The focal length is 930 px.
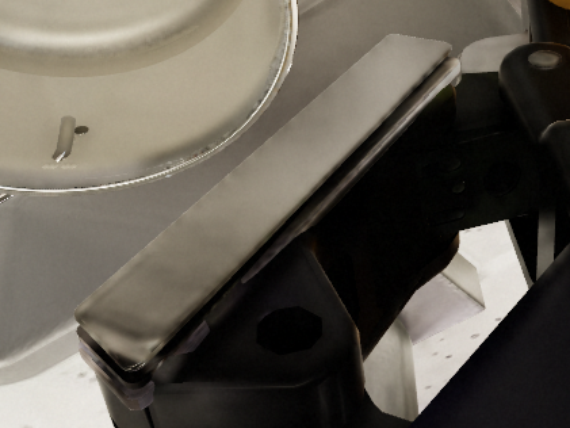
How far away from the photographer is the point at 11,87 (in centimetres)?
30.4

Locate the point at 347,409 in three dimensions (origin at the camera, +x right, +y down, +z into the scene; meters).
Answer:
(0.006, 0.017, 0.085)

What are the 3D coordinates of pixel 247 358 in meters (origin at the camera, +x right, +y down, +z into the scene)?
(-0.003, 0.012, 0.083)

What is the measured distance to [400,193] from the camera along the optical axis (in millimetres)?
115

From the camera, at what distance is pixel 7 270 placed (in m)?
0.362

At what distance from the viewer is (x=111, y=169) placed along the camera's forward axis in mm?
289

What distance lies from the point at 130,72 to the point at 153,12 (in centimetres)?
2.1

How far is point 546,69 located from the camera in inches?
4.56

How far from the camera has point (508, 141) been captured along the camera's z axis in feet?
0.385

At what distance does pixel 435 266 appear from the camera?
0.411 feet

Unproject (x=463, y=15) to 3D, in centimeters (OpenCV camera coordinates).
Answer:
(5.4, -6.0, 27.4)

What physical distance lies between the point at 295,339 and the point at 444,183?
39 millimetres

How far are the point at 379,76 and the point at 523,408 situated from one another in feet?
0.160

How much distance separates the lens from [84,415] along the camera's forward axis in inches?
15.11

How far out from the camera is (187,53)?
11.99 inches
